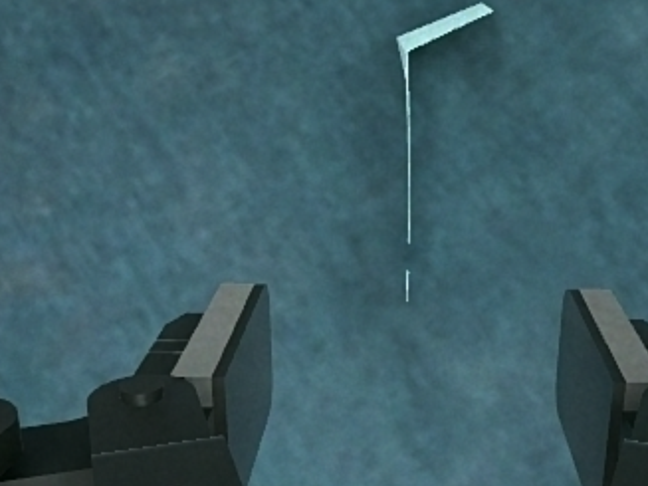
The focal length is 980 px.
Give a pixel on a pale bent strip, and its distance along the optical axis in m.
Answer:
(470, 12), 0.225 m

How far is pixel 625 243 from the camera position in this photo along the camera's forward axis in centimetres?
23.2

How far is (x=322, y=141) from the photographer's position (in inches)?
9.30

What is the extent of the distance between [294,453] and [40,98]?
10.2 centimetres

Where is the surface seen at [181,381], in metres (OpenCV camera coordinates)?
(-0.017, 0.016, 0.117)

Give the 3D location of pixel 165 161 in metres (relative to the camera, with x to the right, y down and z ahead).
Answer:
(-0.037, -0.019, 0.239)

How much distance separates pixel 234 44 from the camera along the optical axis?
23.7 cm

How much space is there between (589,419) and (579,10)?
13.0 centimetres

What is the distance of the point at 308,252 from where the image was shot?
238 mm

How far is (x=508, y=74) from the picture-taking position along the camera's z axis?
0.232m

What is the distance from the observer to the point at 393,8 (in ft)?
0.766

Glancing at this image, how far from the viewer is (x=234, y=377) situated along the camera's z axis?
0.127m

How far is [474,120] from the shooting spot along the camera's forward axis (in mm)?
233

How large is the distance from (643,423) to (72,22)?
178 mm
